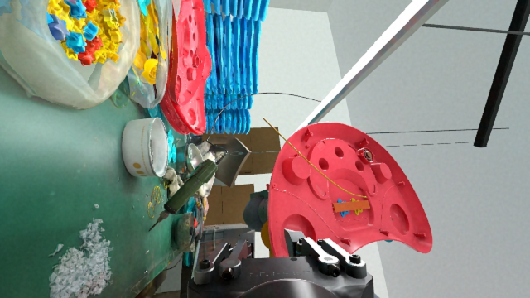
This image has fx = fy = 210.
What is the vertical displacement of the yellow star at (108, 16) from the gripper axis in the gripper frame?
up: 0.294 metres
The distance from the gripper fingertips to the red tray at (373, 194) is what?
roughly 0.232 metres
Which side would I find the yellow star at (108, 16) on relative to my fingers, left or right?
left
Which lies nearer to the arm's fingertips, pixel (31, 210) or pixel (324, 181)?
pixel (324, 181)
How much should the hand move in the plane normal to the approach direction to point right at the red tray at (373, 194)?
right: 0.188 metres, up: 0.022 metres
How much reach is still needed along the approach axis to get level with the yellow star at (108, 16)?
roughly 0.069 metres
